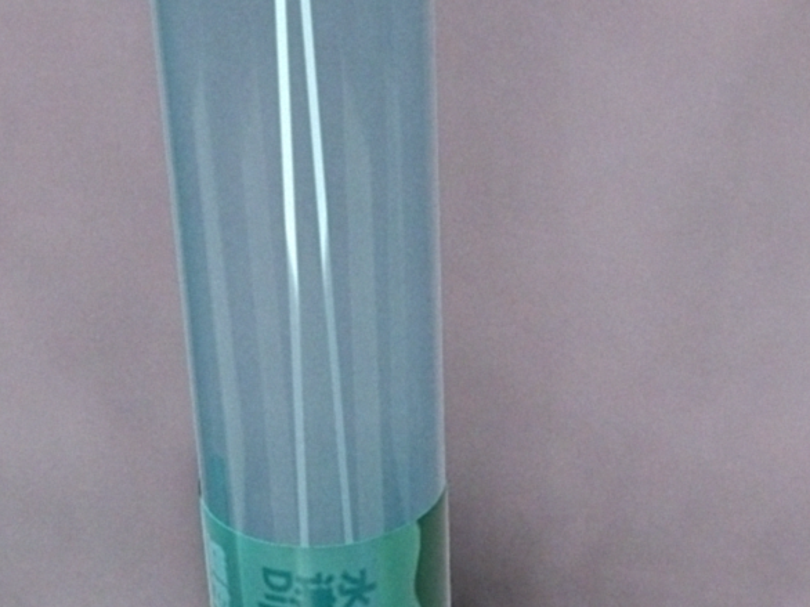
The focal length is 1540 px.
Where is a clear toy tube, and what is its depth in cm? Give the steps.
Position in the image: (343, 346)
Edges: (182, 308), (440, 301)
Span in pixels = √((440 − 182)² + (308 − 301)²) = 258 px
Real span ≈ 2.6 cm
Depth = focal length × real span ÷ span in pixels = 1540 × 2.6 ÷ 258 = 15.5 cm
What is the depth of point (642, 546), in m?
0.188
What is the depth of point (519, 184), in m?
0.172
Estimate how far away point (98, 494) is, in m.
0.203
